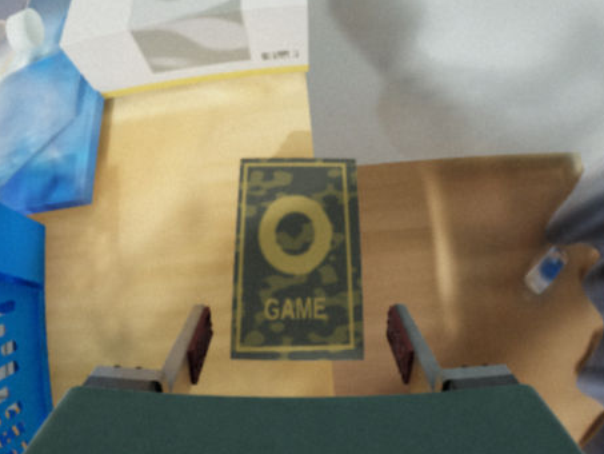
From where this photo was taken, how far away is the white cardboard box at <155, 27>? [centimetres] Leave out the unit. 21.4
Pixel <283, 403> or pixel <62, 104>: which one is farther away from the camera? pixel <62, 104>
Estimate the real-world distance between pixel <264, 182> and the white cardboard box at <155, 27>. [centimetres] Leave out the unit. 10.9
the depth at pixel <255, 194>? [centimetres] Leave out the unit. 21.0
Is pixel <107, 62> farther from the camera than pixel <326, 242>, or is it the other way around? pixel <107, 62>
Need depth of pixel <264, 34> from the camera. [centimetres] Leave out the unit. 23.3
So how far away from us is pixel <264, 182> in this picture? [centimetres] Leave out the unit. 21.2
